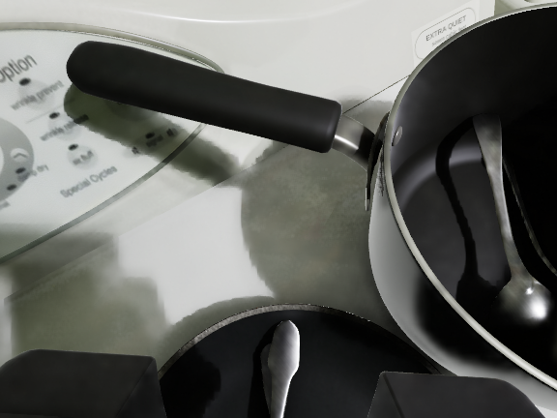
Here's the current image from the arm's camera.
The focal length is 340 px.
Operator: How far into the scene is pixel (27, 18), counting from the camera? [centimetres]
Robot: 19.0 centimeters
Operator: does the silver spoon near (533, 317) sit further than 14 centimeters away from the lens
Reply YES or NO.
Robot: YES
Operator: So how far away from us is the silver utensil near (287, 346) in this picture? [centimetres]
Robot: 20.4 centimeters
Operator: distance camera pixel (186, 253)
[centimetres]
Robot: 26.4 centimeters
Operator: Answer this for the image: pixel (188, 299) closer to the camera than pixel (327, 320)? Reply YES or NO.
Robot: NO
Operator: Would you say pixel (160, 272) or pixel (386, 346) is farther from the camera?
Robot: pixel (160, 272)
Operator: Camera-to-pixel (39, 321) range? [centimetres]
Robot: 25.7 centimeters
